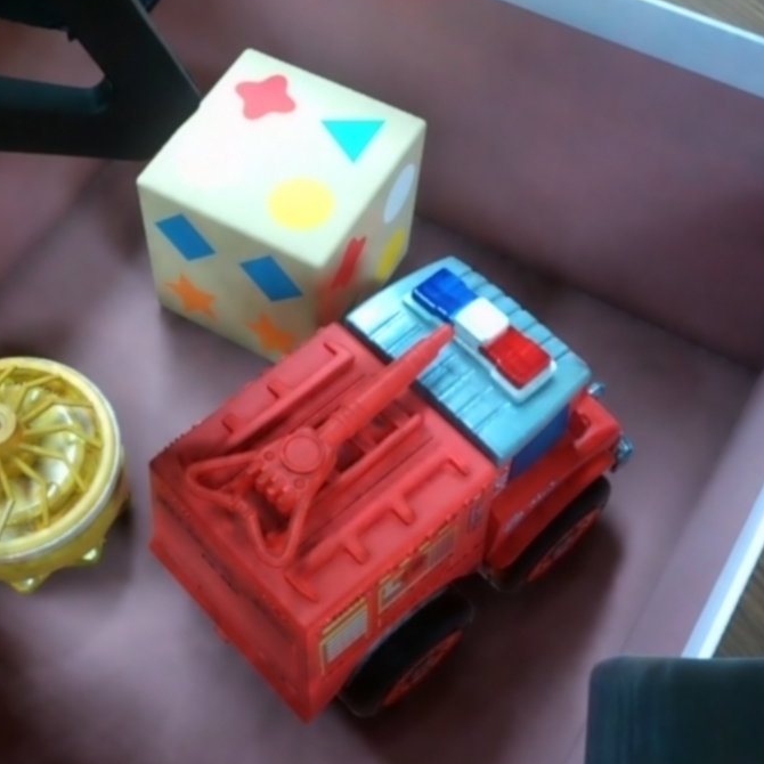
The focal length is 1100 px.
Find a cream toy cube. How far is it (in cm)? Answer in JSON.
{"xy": [325, 176], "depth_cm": 25.0}
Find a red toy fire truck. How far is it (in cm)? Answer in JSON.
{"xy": [331, 521], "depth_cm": 19.0}
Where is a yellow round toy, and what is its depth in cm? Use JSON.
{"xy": [40, 489], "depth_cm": 24.3}
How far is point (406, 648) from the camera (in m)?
0.21
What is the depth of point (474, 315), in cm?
20.2
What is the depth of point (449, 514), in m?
0.19
